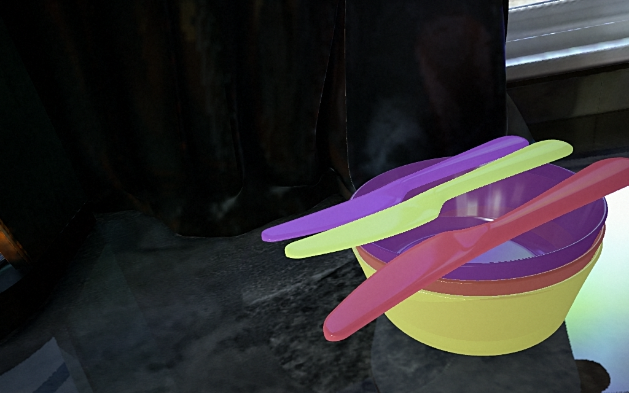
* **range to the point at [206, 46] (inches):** 14.5
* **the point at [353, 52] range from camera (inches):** 12.4
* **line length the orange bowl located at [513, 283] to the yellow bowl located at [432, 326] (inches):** 1.8
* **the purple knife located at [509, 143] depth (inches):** 8.9
